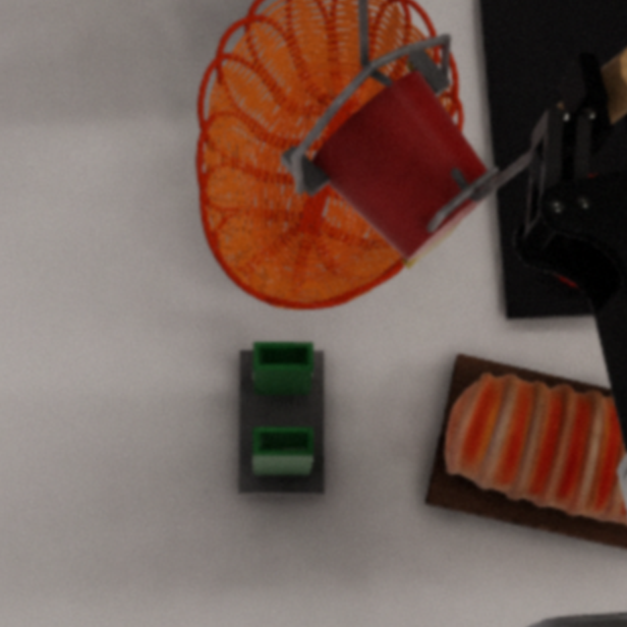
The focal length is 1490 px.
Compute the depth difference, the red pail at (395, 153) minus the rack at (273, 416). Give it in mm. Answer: roughly -119 millimetres
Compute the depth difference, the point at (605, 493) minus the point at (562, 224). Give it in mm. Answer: roughly 264 millimetres
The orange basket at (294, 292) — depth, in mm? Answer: roughly 777 millimetres
